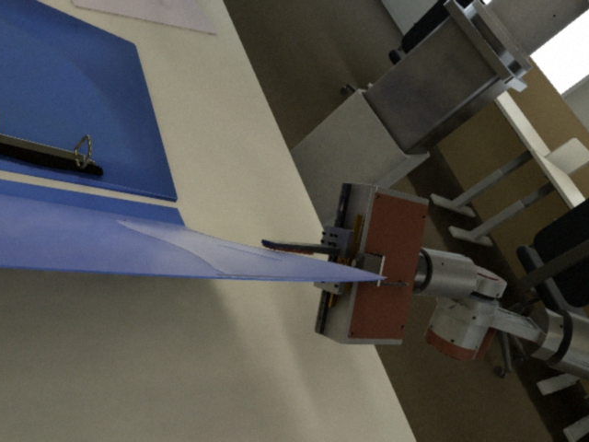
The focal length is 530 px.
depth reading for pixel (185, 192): 0.61 meters
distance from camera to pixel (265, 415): 0.50 meters
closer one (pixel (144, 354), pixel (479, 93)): Pixel (144, 354)
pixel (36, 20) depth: 0.59 meters
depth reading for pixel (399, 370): 2.16 meters
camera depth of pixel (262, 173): 0.76 meters
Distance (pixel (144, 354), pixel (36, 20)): 0.40 meters
